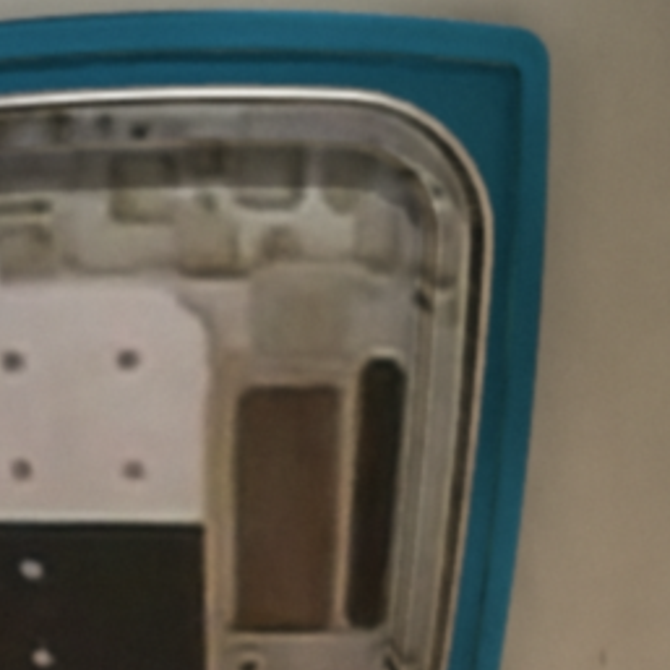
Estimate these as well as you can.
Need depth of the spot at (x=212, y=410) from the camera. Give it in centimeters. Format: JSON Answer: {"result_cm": 7.2}
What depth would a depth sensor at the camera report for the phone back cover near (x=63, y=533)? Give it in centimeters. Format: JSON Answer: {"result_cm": 7.3}
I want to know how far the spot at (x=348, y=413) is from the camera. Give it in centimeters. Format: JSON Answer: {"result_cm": 7.3}
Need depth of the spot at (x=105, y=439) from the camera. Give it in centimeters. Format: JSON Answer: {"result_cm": 7.1}
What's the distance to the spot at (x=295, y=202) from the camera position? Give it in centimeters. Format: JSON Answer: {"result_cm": 6.9}
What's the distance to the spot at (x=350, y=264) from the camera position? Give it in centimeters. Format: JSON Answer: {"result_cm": 7.1}
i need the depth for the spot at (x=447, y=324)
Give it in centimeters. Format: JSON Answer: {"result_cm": 6.9}
